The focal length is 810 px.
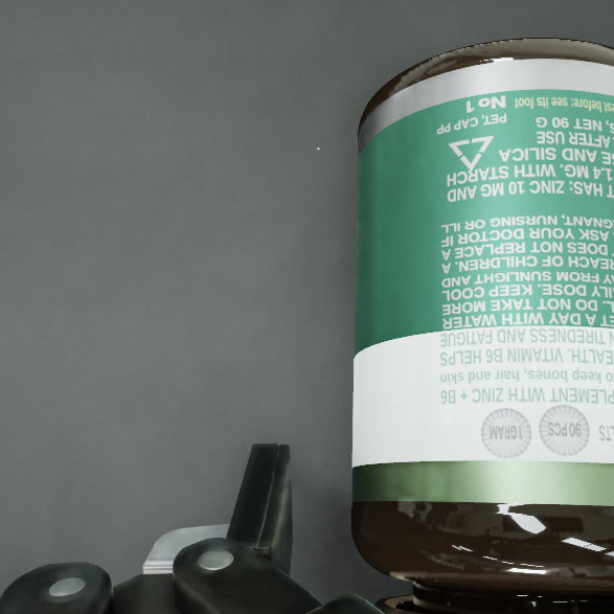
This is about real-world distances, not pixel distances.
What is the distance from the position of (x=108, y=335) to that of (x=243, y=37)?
86mm

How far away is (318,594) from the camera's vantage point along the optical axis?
0.178 m

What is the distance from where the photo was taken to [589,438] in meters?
0.122

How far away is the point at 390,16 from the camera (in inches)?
8.38

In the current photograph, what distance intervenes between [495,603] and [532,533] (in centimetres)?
1.7

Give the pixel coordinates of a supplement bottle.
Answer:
[574,434]

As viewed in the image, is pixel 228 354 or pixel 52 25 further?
pixel 52 25

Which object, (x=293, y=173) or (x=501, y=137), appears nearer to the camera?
(x=501, y=137)

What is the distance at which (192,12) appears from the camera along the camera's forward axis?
0.215 m

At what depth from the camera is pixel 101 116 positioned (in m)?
0.208

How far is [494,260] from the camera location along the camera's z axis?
0.428ft

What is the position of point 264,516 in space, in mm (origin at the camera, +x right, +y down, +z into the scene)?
(-7, 32, 126)

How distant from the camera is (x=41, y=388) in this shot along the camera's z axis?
19.1 centimetres

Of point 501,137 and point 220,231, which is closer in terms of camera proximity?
point 501,137

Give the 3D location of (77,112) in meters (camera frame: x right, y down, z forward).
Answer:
(-0.059, -0.050, 0.209)

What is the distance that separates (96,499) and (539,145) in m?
0.122

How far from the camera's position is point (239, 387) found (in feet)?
0.622

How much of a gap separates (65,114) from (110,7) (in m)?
0.033
